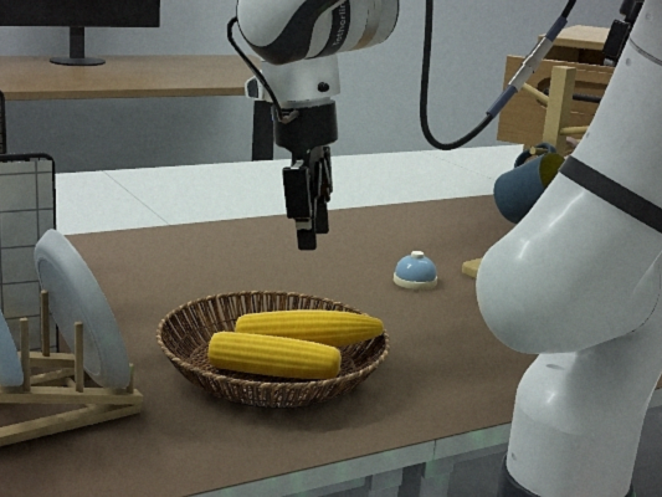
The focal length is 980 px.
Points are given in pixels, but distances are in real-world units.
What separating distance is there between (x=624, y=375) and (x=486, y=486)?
1.608 metres

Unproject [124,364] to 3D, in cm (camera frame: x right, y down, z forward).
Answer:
(-20.9, 11.8, 99.2)

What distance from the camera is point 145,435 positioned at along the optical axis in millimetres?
1012

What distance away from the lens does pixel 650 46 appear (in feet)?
2.353

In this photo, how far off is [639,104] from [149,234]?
1063 millimetres

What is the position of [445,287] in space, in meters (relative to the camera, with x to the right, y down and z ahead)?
(0.174, 0.059, 1.497)

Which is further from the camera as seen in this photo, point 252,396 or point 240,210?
point 240,210

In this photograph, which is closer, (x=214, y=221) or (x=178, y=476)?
(x=178, y=476)

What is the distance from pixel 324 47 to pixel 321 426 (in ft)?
1.312

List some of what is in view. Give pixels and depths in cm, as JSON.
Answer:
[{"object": "light blue plate", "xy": [4, 357], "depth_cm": 91.4}, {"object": "wooden mug rack", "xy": [552, 136], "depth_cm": 148.1}, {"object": "gray plate", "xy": [108, 358], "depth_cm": 98.3}]

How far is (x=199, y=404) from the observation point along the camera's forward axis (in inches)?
42.72

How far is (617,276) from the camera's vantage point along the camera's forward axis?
0.749 meters

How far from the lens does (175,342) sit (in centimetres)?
118.0

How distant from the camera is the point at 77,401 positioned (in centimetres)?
100.6

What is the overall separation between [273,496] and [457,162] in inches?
58.14

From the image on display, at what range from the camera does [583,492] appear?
84.5 cm

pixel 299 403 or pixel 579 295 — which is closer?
pixel 579 295

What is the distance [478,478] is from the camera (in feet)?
7.903
